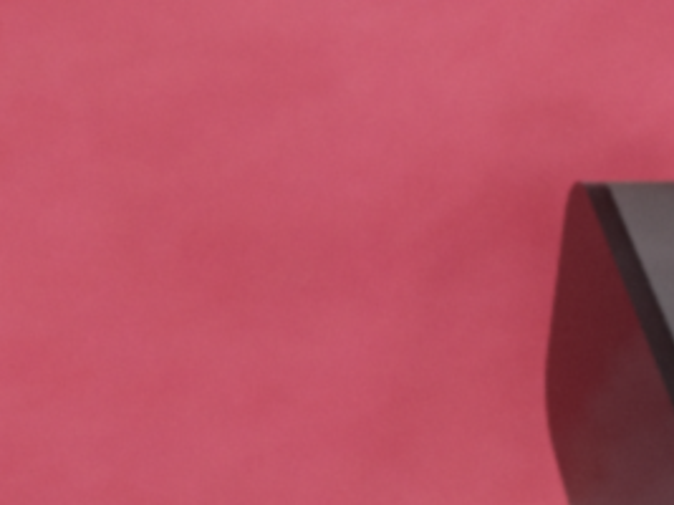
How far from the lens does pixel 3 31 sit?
0.384 ft

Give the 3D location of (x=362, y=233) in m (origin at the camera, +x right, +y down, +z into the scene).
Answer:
(0.002, -0.002, 0.129)

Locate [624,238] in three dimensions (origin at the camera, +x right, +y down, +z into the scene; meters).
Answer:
(0.018, -0.001, 0.094)

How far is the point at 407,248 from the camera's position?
13.0 centimetres

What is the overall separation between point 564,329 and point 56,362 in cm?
5.2

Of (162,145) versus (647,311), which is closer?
(647,311)

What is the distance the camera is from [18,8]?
0.380 ft

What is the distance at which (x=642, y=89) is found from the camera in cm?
12.2

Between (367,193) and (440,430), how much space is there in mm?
28

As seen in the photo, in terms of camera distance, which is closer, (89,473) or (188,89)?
(188,89)

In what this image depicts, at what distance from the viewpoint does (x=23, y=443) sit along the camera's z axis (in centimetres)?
14.1

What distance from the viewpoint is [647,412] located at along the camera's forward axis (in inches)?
3.35

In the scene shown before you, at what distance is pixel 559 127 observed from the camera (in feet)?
0.406

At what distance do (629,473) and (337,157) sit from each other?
0.045 m

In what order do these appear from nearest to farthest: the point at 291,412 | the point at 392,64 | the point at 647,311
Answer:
the point at 647,311
the point at 392,64
the point at 291,412

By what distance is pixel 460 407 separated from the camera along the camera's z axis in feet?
0.460

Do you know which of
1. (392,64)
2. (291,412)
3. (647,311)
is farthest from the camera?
(291,412)

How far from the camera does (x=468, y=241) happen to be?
130mm

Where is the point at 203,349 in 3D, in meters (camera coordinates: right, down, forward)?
(-0.012, 0.009, 0.136)
